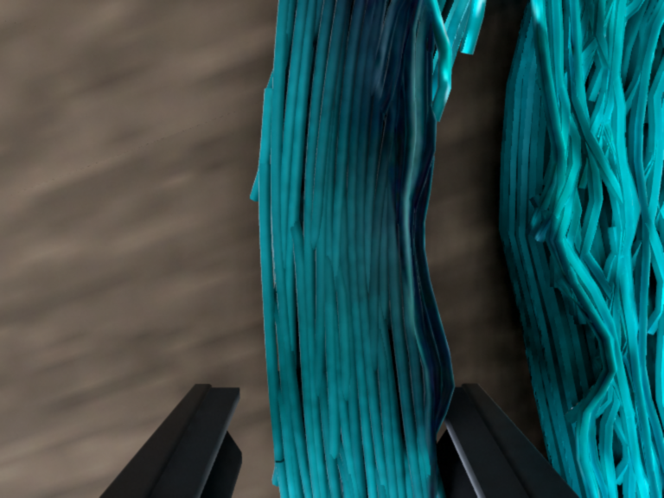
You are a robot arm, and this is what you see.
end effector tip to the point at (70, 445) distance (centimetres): 9.1
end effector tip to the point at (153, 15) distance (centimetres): 12.3
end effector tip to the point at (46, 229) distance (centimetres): 10.2
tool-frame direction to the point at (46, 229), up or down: up
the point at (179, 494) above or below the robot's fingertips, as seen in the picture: below
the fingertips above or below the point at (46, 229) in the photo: below
